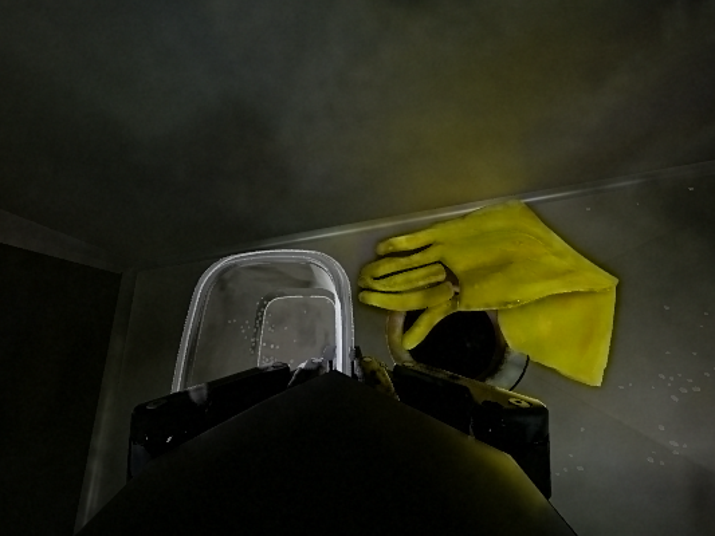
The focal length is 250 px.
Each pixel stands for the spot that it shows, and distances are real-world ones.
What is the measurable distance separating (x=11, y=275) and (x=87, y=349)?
8.6cm

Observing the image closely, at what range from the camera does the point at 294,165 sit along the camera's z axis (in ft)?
0.58

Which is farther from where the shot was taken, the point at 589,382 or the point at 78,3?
the point at 589,382

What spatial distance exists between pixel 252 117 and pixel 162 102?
0.04 metres

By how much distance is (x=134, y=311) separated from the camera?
26.7cm

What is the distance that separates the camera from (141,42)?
102mm

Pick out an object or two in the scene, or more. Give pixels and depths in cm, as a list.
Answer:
- yellow glove (549, 318): 22.6 cm

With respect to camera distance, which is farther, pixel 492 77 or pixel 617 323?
pixel 617 323

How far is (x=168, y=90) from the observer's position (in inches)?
4.74

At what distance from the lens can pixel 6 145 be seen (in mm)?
133

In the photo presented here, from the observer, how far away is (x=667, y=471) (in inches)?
7.50

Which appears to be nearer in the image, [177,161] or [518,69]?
[518,69]

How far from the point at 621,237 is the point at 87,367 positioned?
1.679 ft

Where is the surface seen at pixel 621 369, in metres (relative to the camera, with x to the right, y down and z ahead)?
(0.209, 0.081, 0.213)

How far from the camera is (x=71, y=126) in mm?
129

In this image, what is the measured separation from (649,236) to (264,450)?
1.134 feet

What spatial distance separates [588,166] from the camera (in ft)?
0.73

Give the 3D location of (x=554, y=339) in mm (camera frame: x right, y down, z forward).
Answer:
(164, 60, 221)
